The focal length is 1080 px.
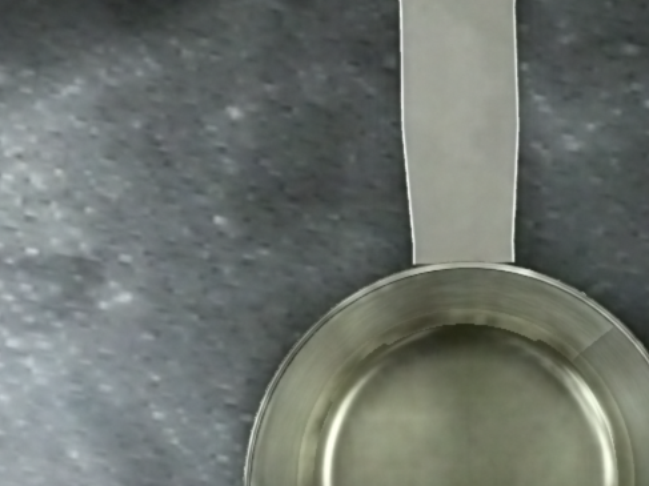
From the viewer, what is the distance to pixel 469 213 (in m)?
0.103

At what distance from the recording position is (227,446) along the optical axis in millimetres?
133

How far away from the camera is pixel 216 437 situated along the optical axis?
133 mm

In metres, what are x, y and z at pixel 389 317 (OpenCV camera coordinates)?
(0.007, 0.008, 0.118)

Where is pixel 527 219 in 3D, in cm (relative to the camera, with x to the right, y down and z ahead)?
(2.4, -0.3, 12.7)

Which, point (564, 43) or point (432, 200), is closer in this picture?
point (432, 200)

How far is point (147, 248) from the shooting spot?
0.132 metres

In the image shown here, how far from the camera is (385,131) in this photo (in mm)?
128

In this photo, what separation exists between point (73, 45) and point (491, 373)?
0.062 m

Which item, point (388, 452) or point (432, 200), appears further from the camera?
point (388, 452)

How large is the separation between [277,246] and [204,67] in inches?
0.90

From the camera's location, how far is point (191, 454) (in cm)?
13.4

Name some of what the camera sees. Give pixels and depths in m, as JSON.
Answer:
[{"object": "measuring cup", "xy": [373, 465], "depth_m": 0.125}]

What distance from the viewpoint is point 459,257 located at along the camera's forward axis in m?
0.102

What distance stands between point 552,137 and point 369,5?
0.026 m

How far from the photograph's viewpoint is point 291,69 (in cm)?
12.8

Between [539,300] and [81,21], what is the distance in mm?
63
